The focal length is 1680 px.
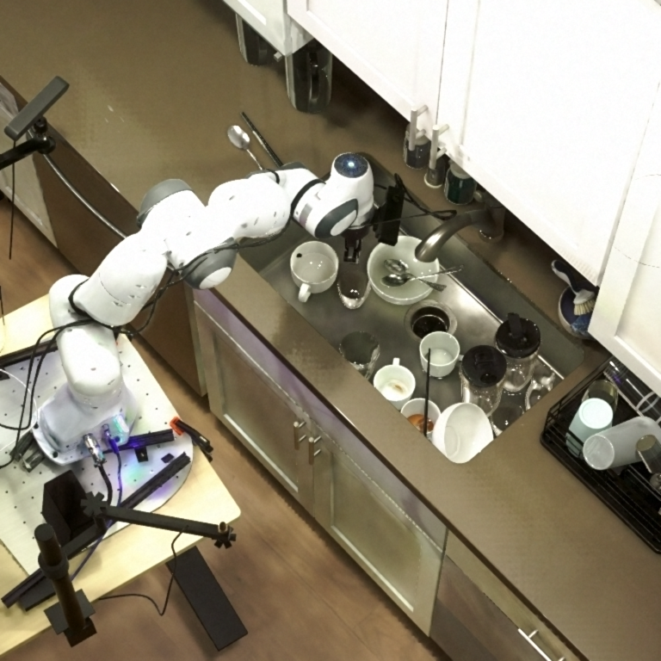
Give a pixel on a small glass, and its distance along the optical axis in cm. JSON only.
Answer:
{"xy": [358, 285], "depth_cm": 385.8}

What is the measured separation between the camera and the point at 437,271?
3831 millimetres

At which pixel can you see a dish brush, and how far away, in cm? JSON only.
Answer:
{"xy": [587, 298], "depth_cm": 357.3}

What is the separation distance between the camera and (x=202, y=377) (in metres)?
4.343

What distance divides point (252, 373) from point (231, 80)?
2.253ft

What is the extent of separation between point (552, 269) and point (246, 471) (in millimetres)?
1177

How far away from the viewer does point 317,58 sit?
144.24 inches

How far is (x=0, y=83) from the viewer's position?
4034 mm

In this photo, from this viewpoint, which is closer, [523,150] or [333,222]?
[523,150]

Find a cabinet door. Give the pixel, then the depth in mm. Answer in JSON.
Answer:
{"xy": [404, 569], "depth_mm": 3945}

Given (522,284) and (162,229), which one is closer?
(162,229)

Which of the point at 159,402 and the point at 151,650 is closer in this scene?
the point at 159,402

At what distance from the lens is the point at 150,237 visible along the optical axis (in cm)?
307.9

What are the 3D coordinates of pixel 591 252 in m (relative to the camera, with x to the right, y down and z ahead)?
(0.453, -0.135, 2.920)

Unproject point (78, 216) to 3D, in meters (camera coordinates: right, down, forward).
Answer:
(-0.635, -0.288, 4.247)

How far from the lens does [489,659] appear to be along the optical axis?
3.846 meters

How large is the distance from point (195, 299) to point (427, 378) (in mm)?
583

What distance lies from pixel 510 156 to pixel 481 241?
0.789 m

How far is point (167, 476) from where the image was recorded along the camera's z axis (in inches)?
138.20

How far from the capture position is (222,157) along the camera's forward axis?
12.568ft
